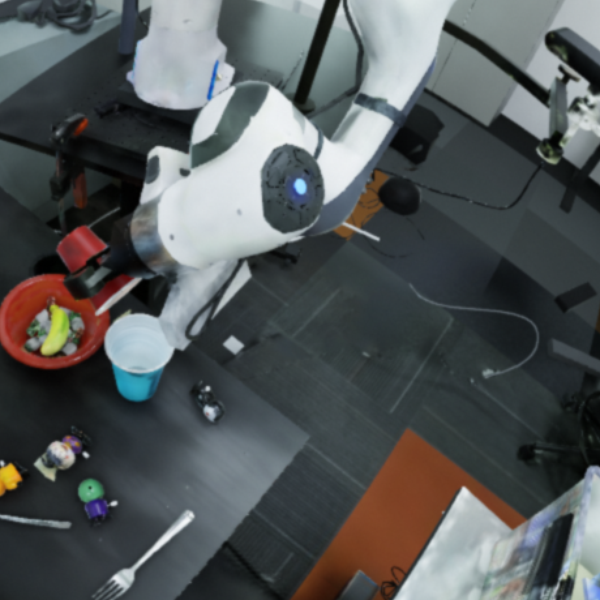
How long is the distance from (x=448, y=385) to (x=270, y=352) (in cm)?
67.8

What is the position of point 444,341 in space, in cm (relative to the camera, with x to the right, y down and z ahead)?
(56.9, 15.5, 207.4)

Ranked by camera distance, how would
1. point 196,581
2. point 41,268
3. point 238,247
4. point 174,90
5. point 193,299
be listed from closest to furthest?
point 238,247 < point 193,299 < point 174,90 < point 41,268 < point 196,581

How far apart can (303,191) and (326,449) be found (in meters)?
1.34

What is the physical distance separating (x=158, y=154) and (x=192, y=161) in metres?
0.07

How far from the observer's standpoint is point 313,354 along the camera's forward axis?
1852 millimetres

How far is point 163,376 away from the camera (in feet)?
2.66

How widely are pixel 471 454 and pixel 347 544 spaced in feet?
1.93

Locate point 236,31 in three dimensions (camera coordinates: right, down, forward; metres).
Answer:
(-0.149, -0.693, 1.268)

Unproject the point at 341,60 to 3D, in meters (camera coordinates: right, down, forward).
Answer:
(0.114, -0.619, 1.305)

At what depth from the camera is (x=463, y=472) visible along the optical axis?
171.8cm

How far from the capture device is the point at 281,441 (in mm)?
800

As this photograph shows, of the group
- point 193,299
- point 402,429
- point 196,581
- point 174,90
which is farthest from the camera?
point 402,429

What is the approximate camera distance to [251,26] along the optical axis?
1.31 m

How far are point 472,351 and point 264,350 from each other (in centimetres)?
86.4

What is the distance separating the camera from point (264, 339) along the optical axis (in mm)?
1832

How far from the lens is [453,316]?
2.18 m

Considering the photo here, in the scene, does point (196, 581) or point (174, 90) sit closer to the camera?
point (174, 90)

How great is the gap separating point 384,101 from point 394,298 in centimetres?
166.0

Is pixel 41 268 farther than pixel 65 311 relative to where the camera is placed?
Yes

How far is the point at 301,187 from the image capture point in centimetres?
41.3

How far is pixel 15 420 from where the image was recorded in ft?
2.27
